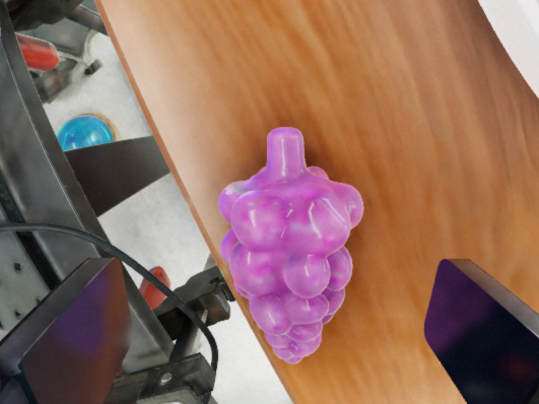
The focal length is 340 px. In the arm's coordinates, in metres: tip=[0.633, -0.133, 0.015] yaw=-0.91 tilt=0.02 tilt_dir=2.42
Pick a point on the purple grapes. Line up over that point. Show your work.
Purple grapes: at (288, 216)
Where the gripper would land: (281, 271)
Gap right in the image: about 0.001 m
Gap up in the image: about 0.016 m
Image right, in the arm's axes = (cos(yaw), sin(yaw)) = (cos(-0.91), sin(-0.91)) = (0.614, -0.790)
Image up, in the arm's axes = (-sin(yaw), cos(yaw)) = (0.790, 0.614)
Move = gap right * image right + gap up * image up = 0.001 * (0.614, -0.790) + 0.016 * (0.790, 0.614) = (0.013, 0.009) m
New position = tip + move = (0.633, -0.133) + (0.013, 0.009) = (0.646, -0.124) m
Length of the move = sqrt(0.013^2 + 0.009^2) = 0.016 m
Lined up before moving (within 0.02 m)? 0.016 < 0.02, so yes
